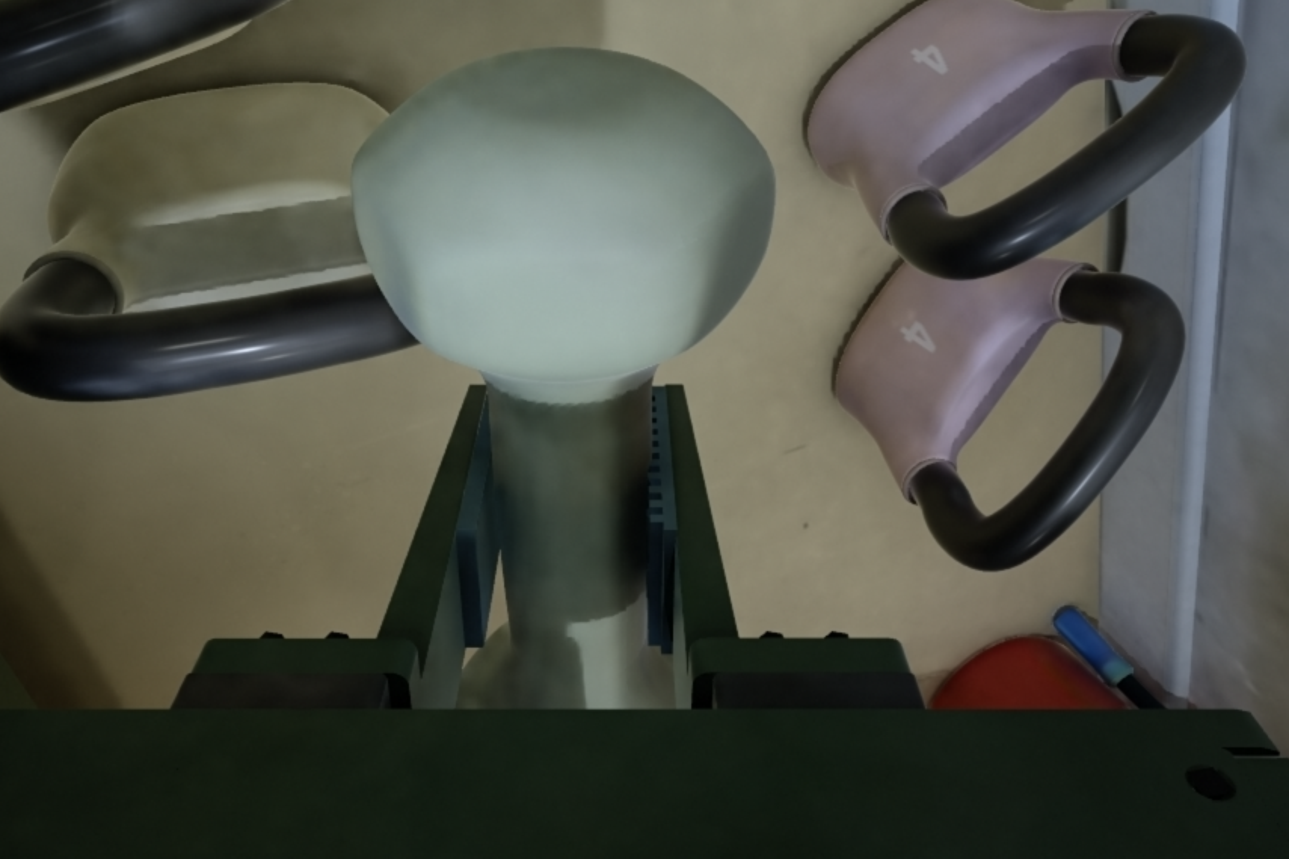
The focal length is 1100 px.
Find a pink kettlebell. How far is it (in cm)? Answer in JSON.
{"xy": [919, 376], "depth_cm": 58.0}
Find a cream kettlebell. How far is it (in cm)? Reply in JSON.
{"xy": [201, 270], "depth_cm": 39.1}
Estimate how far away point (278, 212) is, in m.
0.391
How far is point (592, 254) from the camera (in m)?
0.130
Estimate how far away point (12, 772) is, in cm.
11.1
